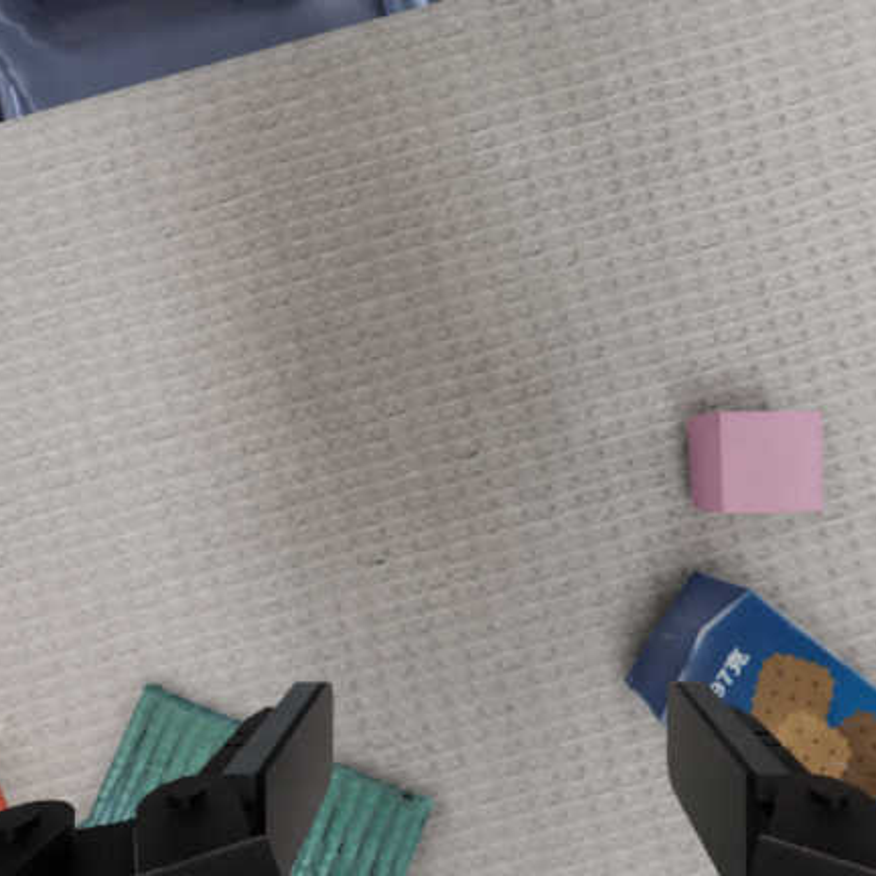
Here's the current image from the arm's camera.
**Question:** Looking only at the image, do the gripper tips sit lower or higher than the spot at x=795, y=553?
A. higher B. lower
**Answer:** B

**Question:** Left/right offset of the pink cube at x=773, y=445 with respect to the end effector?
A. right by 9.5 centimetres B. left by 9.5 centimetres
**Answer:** A

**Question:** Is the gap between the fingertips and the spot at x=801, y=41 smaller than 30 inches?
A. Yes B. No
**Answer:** A

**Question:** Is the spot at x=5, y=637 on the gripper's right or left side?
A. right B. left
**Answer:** B

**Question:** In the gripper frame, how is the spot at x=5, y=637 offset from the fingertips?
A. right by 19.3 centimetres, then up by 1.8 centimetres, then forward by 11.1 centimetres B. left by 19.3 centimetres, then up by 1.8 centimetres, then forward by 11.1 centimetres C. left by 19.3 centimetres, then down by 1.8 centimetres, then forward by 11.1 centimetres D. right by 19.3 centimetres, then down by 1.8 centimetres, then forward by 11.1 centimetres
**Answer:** C

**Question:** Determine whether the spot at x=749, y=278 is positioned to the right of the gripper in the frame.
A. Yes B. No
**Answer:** A

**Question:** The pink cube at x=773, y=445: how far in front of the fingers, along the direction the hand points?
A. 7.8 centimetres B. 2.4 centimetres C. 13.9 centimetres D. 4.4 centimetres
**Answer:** A

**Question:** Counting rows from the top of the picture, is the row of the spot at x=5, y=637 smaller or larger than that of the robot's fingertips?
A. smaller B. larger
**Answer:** A

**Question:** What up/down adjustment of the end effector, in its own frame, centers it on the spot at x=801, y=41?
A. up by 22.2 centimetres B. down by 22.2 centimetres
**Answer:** A

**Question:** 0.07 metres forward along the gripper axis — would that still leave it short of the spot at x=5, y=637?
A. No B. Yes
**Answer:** B

